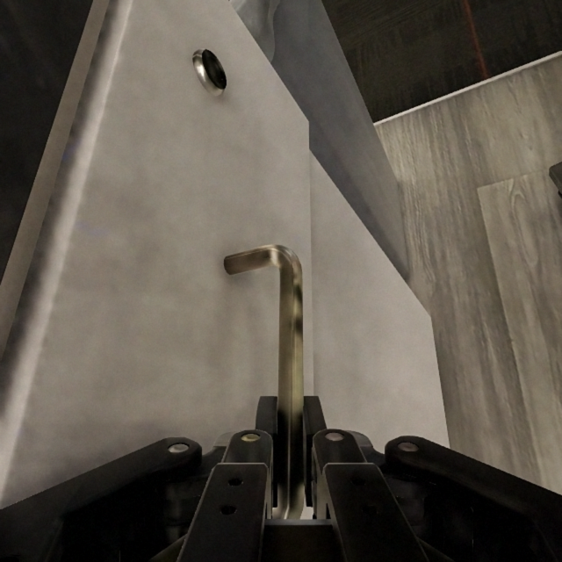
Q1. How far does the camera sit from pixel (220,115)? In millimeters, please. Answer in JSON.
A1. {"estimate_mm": 199}

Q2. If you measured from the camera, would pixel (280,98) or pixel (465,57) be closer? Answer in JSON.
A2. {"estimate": "pixel (280,98)"}

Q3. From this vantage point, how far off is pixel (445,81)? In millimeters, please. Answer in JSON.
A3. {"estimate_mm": 1053}

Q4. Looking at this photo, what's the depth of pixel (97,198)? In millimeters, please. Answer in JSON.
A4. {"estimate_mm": 124}

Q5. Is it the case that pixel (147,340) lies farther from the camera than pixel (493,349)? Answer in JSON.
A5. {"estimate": false}

